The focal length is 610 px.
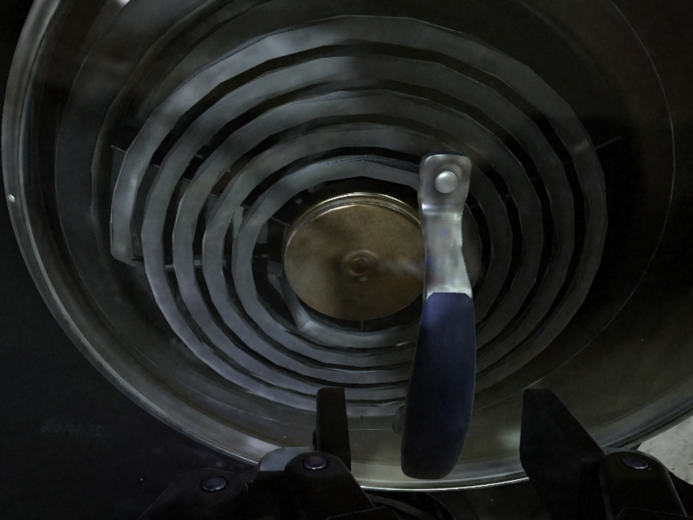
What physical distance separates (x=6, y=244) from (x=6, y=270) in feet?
0.048

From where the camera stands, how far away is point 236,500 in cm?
10.5

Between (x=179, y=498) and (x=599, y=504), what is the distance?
0.259ft

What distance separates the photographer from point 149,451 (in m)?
0.339

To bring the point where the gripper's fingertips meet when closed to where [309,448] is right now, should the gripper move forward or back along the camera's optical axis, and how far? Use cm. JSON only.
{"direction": "back", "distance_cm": 3.3}

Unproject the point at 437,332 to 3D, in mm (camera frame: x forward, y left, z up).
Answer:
(162, -24, -19)

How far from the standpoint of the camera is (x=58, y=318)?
0.839ft

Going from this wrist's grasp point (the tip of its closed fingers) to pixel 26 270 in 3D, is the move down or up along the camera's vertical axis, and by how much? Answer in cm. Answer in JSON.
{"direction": "up", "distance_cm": 3.8}

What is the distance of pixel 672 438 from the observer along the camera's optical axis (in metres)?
0.405

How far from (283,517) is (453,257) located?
88 mm

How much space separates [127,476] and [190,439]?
5.5cm

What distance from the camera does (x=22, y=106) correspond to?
195mm

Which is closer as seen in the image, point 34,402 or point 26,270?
point 26,270

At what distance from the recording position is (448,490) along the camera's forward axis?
0.328 meters

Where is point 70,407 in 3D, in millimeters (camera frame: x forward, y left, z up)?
(316, 144, -77)

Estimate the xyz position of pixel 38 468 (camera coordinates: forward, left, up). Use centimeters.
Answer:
(34.9, 17.7, -12.0)

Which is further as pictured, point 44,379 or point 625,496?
point 44,379

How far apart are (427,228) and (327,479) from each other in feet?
0.289

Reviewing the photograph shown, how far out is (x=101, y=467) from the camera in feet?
1.143

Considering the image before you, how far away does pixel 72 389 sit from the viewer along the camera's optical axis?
1.010 ft

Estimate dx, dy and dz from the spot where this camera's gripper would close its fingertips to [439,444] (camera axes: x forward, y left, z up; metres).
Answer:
(0.012, -0.004, -0.011)

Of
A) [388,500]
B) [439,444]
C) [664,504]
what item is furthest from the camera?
[388,500]

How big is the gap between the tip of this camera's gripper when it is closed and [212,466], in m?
0.223

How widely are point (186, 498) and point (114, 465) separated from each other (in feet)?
0.906

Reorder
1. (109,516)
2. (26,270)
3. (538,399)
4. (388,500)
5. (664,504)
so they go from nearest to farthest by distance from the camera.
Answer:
(664,504)
(538,399)
(26,270)
(388,500)
(109,516)

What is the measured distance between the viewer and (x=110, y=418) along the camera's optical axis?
322 millimetres

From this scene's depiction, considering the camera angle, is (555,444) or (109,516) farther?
(109,516)
